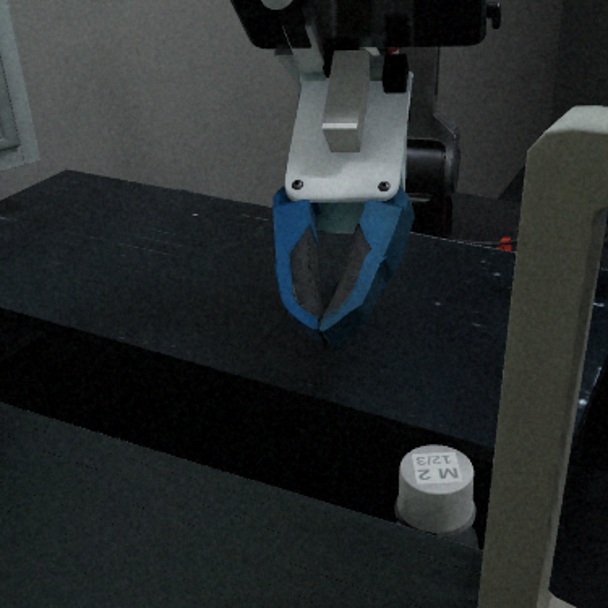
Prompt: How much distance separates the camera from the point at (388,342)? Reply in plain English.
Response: It's roughly 575 mm from the lens.

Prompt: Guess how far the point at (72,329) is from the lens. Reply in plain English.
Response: Somewhere near 614 mm.

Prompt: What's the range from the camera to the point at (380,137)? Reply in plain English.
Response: It's roughly 519 mm from the lens.

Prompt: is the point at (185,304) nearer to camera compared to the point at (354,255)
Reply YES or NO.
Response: NO

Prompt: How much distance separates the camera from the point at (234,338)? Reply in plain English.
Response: Looks like 590 mm.

